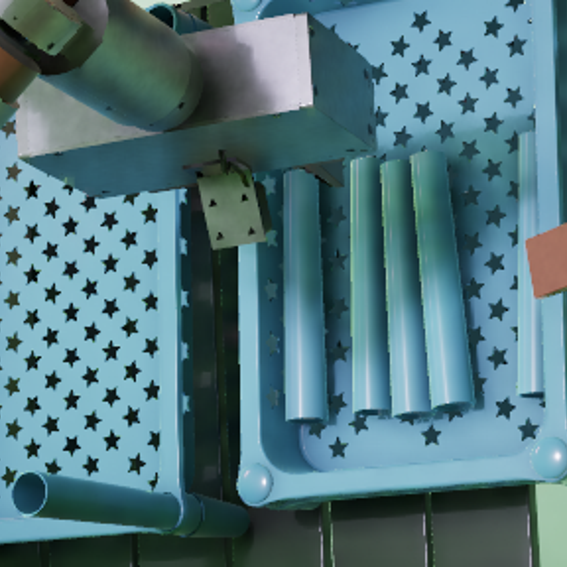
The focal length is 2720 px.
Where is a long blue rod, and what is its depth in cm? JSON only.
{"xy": [440, 211], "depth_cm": 136.3}
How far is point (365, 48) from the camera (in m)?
1.418
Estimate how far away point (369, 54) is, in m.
1.416
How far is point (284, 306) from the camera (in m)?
1.406
